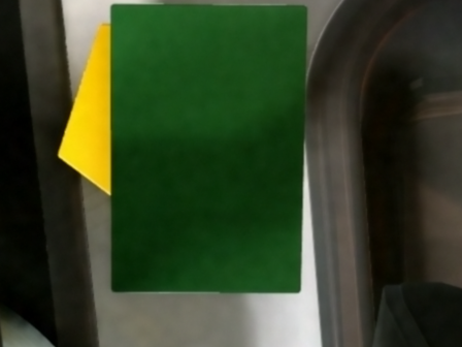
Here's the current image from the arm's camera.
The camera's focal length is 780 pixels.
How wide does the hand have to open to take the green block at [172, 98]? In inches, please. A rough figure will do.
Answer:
1in
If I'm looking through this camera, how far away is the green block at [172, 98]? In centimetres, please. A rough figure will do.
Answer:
About 10cm.
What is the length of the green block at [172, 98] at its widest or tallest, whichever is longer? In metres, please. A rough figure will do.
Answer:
0.04m or so.
